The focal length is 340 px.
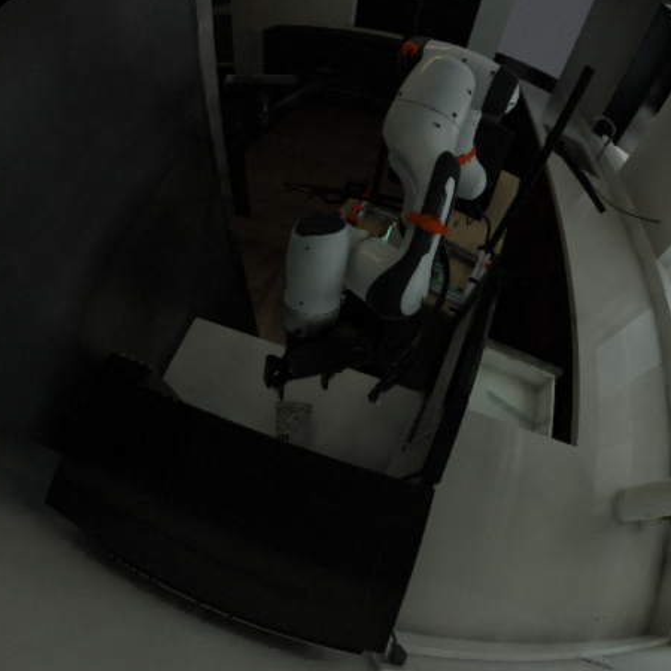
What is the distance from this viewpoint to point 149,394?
503 mm

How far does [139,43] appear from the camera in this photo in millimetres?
356

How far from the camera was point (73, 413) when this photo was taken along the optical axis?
51.5 centimetres

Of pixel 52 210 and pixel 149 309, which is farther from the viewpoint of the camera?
pixel 149 309

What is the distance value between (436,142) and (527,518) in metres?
0.882

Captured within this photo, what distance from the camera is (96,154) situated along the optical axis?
1.316 feet

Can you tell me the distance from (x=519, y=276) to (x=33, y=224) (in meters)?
2.110

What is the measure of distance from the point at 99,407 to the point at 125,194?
1.244 feet

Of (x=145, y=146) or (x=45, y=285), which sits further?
(x=145, y=146)

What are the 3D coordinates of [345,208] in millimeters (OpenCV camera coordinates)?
(35, -477, 1227)

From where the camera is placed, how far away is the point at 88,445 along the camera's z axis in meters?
0.447

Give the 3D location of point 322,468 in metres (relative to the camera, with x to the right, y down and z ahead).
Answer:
(-0.019, 0.193, 0.472)

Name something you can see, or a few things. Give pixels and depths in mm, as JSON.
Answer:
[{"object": "white cylinder", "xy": [664, 501], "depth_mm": 541}]

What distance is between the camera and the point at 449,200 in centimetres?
43.8

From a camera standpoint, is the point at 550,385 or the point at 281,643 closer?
the point at 281,643

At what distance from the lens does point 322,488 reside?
45.8cm

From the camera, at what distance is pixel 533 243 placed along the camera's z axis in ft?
5.638

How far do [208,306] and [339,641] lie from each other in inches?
36.51
